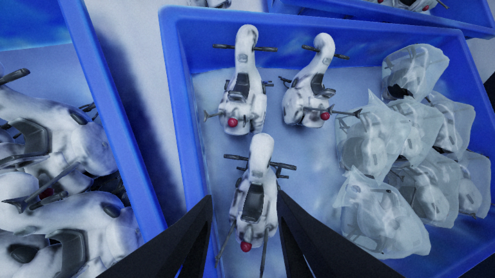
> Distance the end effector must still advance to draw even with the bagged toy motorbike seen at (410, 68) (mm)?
About 253 mm, forward only.
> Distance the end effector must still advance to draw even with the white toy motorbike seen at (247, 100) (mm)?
About 127 mm, forward only.
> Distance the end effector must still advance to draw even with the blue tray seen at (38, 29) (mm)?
About 151 mm, forward only.
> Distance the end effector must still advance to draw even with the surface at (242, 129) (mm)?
About 114 mm, forward only.
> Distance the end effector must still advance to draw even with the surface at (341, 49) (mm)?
About 254 mm, forward only.
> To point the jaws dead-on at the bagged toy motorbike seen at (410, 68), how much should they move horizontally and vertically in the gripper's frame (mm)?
Shift 295 mm to the right and 67 mm up.
